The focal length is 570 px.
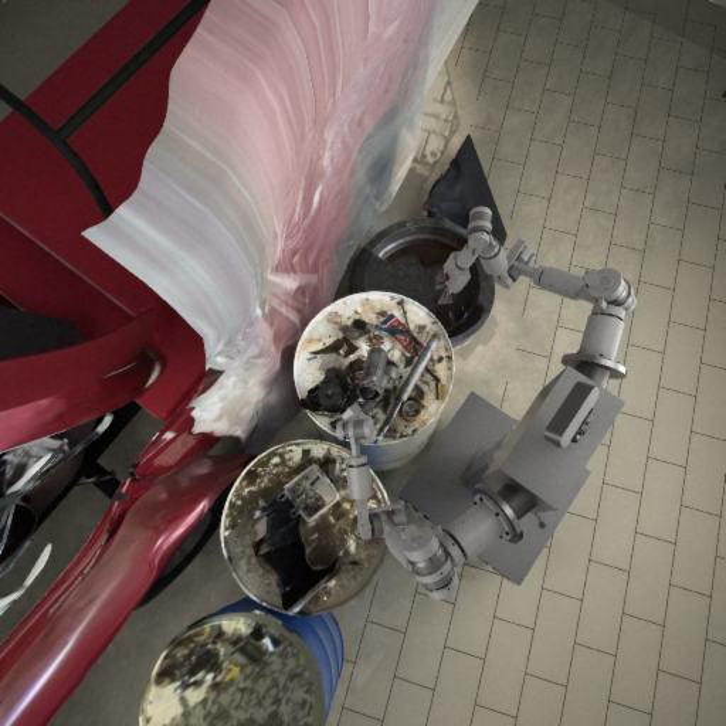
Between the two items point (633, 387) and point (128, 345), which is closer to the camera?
point (128, 345)

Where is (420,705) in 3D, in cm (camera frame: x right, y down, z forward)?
(25.8, 153.8, 254.3)

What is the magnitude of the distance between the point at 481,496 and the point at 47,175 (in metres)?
1.860

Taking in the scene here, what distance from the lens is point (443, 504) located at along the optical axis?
2389 mm

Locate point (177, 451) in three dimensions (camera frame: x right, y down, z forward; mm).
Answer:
(-651, 312, 1993)

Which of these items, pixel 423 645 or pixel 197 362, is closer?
pixel 197 362

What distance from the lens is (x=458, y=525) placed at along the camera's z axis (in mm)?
1370

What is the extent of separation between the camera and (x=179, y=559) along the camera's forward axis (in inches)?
100.95

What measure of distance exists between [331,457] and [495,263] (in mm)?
879

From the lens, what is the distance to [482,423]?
8.141 ft

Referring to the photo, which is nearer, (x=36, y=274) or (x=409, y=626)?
(x=36, y=274)

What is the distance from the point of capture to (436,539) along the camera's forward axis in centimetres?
132.6

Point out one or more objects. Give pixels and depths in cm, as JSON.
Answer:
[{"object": "black cover", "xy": [339, 386], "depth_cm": 201.8}, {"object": "black curved panel", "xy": [278, 556], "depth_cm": 187.5}, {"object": "silver starter motor", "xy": [373, 384], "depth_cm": 193.2}, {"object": "silver shock absorber", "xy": [414, 377], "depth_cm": 204.9}]

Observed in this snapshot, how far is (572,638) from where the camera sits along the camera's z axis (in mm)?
2599

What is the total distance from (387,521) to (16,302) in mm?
1555

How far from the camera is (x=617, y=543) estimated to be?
2.710m

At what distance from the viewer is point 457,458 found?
2441 millimetres

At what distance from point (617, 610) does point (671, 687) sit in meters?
0.372
